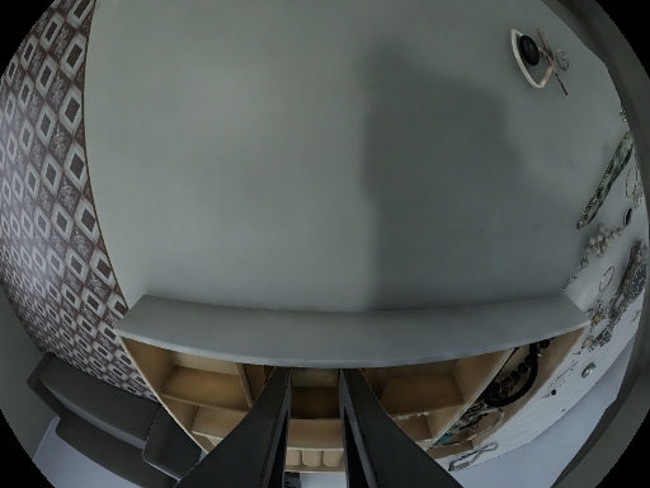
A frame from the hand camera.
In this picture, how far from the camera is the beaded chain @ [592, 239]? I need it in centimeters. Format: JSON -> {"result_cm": 7.2}
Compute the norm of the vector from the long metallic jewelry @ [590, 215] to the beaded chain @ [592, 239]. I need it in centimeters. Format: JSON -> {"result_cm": 1.4}
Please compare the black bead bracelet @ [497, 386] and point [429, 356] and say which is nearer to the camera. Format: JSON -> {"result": "point [429, 356]"}
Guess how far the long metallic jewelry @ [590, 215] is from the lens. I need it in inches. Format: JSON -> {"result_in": 2.7}
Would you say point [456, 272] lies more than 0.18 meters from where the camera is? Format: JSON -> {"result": false}
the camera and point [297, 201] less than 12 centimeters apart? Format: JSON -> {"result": true}
